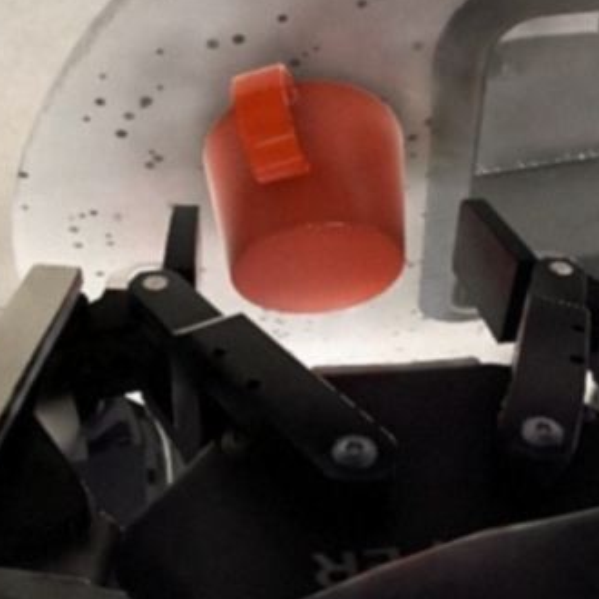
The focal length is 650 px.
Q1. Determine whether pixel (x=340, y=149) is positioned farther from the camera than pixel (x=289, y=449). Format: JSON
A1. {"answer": true}

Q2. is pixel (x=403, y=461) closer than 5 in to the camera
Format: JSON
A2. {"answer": true}

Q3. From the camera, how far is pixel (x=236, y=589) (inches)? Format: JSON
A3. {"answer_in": 2.7}

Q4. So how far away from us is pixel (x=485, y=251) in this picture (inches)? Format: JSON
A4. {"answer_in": 6.0}

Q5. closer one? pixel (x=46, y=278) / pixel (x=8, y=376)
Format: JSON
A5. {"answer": "pixel (x=8, y=376)"}

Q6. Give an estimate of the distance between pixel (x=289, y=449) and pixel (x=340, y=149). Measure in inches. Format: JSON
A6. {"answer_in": 3.6}

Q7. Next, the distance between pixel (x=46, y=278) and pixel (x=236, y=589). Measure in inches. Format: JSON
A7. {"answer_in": 2.6}

